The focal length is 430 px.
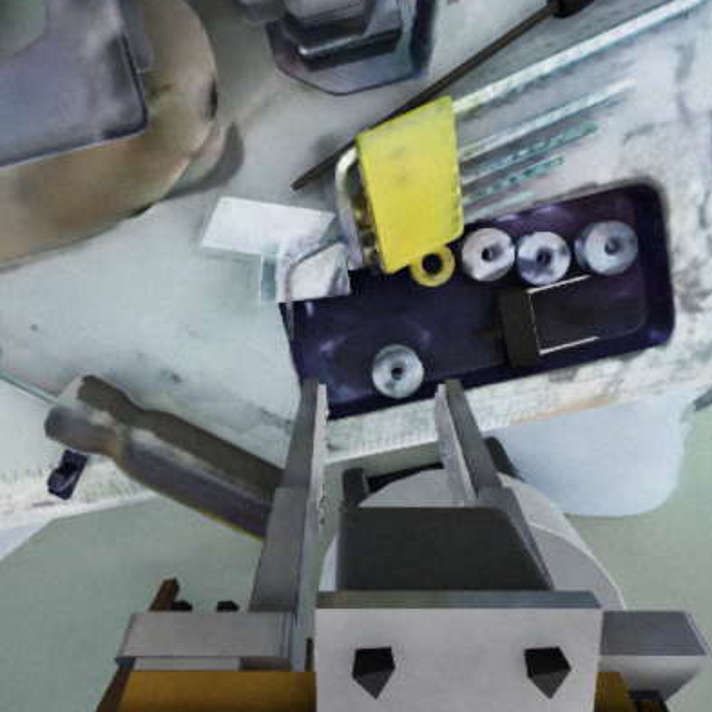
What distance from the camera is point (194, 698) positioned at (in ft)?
0.236

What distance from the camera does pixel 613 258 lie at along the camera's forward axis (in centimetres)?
17.7

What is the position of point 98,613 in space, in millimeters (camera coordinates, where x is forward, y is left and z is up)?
(1210, 663, -633)

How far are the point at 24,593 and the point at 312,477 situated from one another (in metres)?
1.470

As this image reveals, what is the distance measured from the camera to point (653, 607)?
1234mm

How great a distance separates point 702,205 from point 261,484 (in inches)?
8.02

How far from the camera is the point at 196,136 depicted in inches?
5.14

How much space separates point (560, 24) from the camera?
0.145m

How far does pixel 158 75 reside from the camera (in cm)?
11.4

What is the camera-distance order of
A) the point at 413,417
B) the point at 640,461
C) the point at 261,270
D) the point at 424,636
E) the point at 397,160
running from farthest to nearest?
the point at 640,461 > the point at 413,417 > the point at 261,270 > the point at 397,160 > the point at 424,636

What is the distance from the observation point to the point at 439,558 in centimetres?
5.3

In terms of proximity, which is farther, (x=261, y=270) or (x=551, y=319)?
(x=551, y=319)

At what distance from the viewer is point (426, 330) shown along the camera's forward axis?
19.5cm

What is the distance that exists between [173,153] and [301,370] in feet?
0.328

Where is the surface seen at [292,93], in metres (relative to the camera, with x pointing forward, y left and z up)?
(0.150, 0.024, 0.102)

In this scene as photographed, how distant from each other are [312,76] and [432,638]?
16.6 cm
